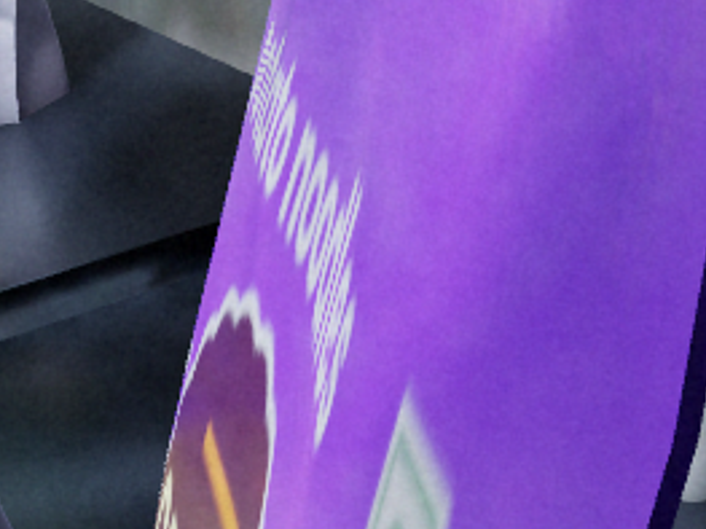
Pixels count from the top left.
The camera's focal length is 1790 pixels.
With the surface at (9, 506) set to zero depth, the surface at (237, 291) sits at -40.9 cm.
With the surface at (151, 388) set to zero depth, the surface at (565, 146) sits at -57.5 cm.
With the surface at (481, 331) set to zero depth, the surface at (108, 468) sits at 52.0 cm.
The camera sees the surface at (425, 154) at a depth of 8.1 cm.
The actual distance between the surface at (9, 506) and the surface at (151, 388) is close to 8.5 cm.
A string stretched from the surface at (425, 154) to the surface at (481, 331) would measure 2.1 cm.
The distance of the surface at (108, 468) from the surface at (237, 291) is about 43.9 cm.
